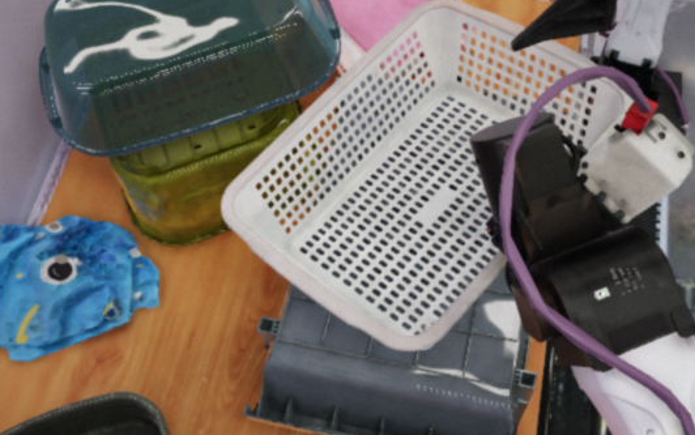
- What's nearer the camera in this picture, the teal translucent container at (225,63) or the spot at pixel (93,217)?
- The teal translucent container at (225,63).
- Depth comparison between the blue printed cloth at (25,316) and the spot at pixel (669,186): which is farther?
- The blue printed cloth at (25,316).
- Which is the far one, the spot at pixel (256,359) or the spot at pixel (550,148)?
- The spot at pixel (256,359).
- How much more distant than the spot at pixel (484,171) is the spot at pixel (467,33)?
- Roughly 0.337 m.
